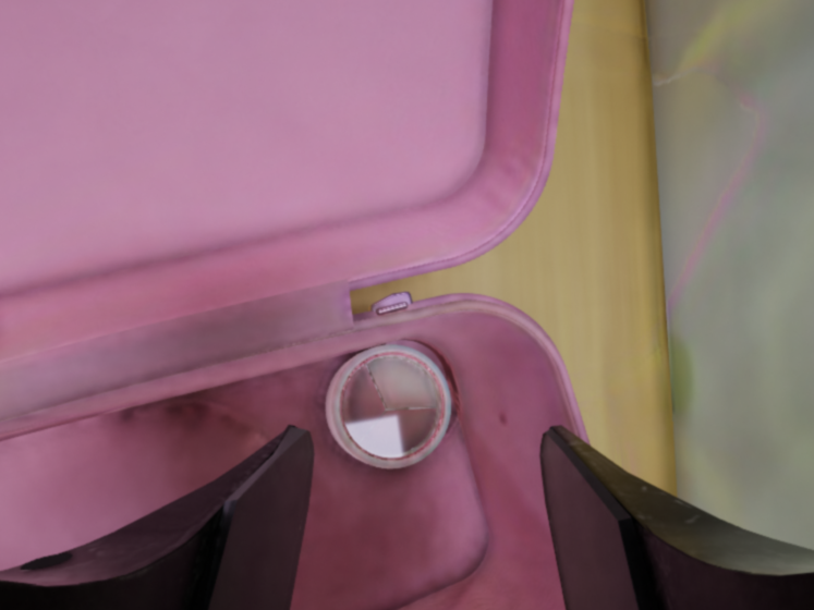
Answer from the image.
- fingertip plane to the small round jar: 4.8 centimeters
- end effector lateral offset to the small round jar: 1.5 centimeters left
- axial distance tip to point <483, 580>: 0.8 centimeters
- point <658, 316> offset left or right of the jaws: 12.0 centimeters right
